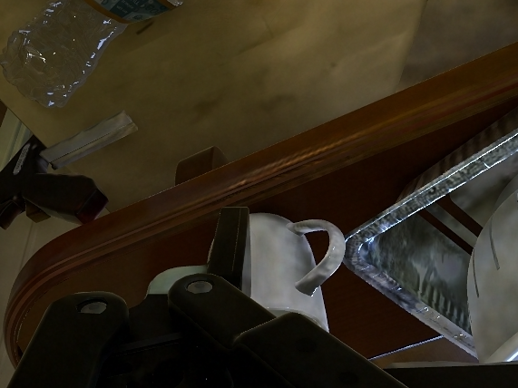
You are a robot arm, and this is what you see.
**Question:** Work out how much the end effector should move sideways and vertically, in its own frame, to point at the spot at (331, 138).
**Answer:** 1.0 cm to the right / 6.1 cm down

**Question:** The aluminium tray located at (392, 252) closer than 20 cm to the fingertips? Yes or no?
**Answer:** no

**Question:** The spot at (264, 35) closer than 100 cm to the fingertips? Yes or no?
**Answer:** yes

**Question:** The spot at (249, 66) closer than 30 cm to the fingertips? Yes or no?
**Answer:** no

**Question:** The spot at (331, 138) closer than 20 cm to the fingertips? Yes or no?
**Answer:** no

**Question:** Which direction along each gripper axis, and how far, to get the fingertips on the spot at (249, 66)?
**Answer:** 5.1 cm to the left / 3.6 cm down / 41.0 cm forward

